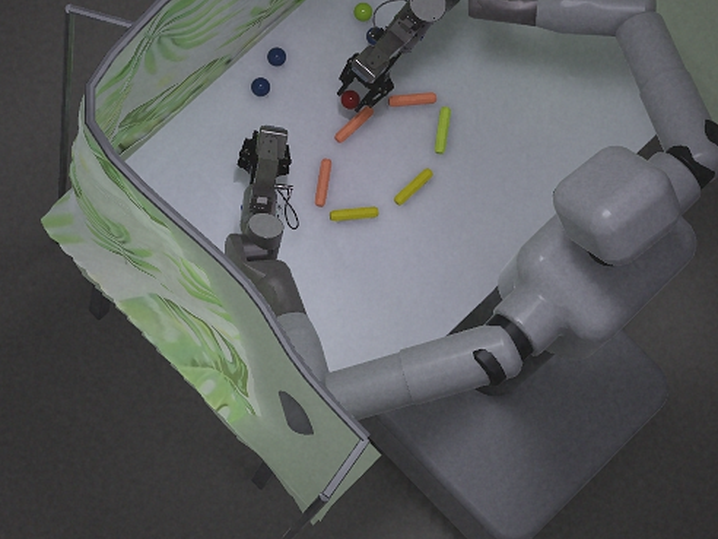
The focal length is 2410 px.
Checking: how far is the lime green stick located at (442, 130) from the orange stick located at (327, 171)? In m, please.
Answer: 0.22 metres
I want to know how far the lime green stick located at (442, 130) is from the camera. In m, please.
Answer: 4.22 metres
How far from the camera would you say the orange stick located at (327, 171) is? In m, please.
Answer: 4.17 metres
